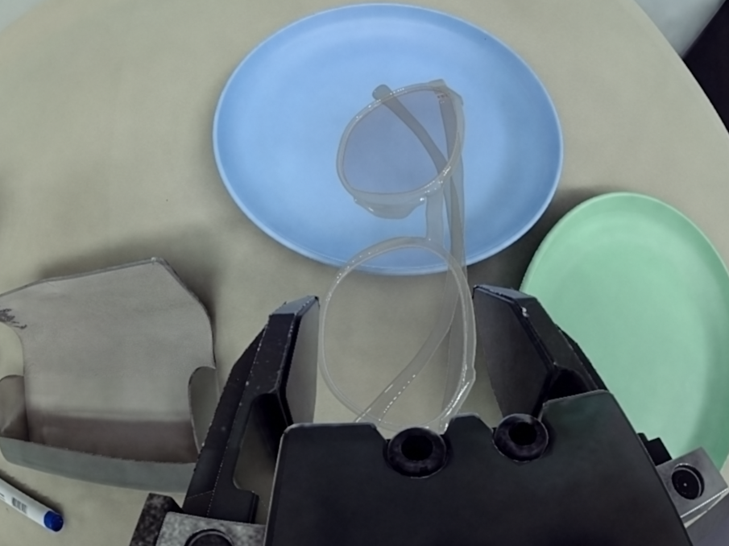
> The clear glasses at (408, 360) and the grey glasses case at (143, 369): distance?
roughly 0.14 metres
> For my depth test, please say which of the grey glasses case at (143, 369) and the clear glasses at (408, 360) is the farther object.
the grey glasses case
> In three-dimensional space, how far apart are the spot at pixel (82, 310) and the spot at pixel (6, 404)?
roughly 0.10 metres
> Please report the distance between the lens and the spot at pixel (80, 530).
roughly 0.13 metres
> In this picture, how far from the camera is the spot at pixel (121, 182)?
roughly 0.19 metres
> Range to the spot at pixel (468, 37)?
roughly 0.20 metres
